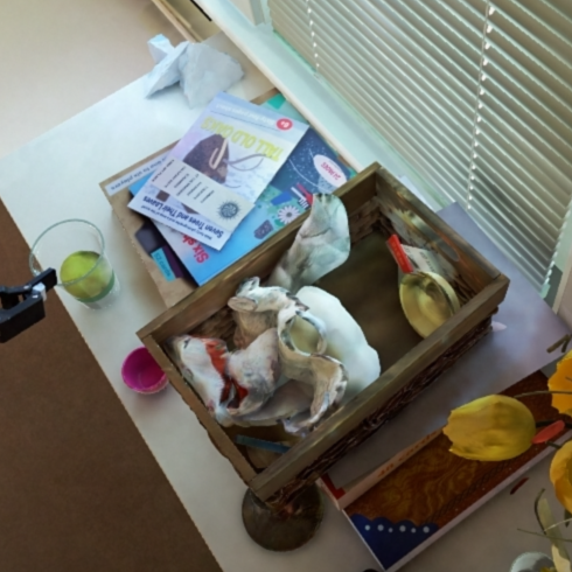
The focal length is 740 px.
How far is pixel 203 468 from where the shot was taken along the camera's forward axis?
0.889 metres

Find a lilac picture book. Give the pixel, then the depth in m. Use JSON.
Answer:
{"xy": [253, 140], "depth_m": 1.029}

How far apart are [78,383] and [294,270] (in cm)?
157.7

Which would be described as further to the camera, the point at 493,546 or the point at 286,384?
the point at 493,546

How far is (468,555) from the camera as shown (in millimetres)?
794

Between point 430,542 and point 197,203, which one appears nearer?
point 430,542

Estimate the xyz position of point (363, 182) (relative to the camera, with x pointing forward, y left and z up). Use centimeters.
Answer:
(76.0, -8.0, 10.6)

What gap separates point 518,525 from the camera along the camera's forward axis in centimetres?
79.9

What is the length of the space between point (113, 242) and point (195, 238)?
0.520 ft

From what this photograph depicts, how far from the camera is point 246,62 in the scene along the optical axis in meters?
1.185

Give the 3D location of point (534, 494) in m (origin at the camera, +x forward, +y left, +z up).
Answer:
(0.811, -0.275, -0.231)

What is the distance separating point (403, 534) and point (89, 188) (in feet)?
2.210

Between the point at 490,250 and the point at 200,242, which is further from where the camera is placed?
the point at 200,242

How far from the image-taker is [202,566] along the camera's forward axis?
1867mm

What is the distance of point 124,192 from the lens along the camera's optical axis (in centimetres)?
103.1

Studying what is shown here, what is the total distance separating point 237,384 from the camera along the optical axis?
69.4 cm

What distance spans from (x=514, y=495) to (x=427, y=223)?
0.326 metres

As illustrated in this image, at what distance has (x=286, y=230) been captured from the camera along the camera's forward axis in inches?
29.15
